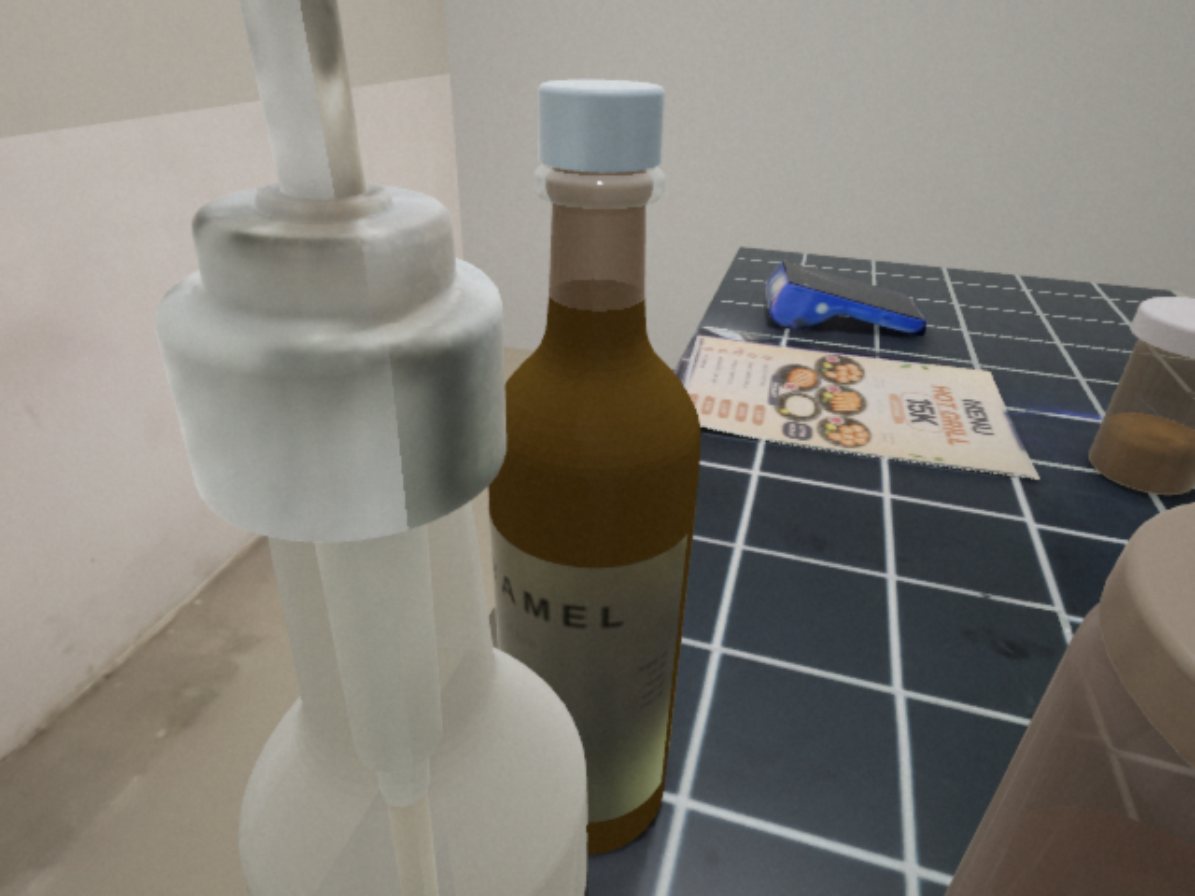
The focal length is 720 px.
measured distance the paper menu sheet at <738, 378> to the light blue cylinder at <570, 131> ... 0.56 metres
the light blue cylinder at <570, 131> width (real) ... 0.03 metres
